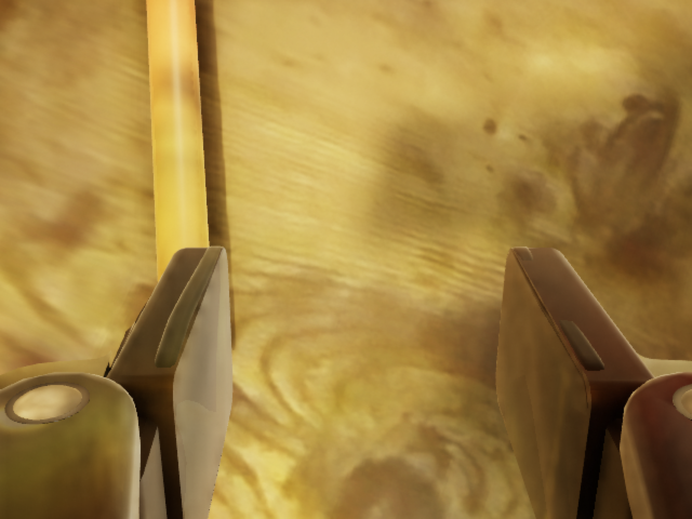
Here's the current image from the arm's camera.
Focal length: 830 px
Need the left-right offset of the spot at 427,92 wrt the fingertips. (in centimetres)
1.8cm right
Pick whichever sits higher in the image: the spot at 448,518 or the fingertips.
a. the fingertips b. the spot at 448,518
a. the fingertips
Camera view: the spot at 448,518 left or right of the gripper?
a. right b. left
a. right
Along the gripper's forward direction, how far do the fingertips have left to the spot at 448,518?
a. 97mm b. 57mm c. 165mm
b. 57mm
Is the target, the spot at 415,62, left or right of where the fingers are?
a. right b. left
a. right
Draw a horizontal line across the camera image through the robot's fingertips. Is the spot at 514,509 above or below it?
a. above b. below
b. below
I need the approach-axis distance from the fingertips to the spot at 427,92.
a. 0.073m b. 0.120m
b. 0.120m
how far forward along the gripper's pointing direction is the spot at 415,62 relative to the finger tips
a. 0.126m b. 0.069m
a. 0.126m
